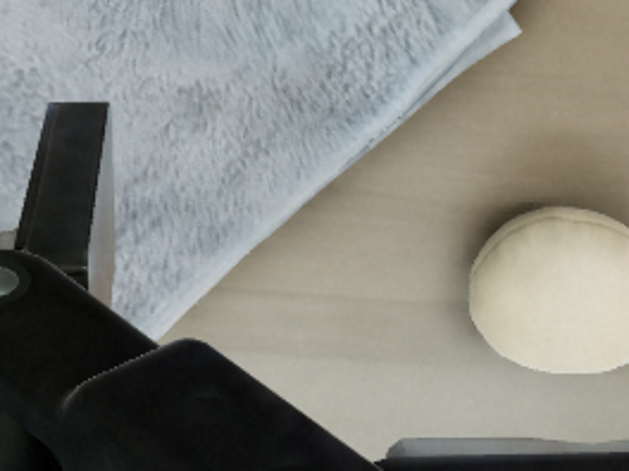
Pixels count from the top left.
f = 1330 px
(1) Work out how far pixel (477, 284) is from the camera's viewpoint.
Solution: About 0.385 m
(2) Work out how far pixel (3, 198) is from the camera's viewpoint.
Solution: About 0.350 m
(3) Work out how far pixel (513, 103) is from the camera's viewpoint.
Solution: About 0.377 m
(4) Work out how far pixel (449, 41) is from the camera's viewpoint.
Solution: About 0.348 m
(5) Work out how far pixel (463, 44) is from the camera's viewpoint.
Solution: About 0.349 m
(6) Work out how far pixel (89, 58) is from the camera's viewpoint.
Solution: About 0.339 m
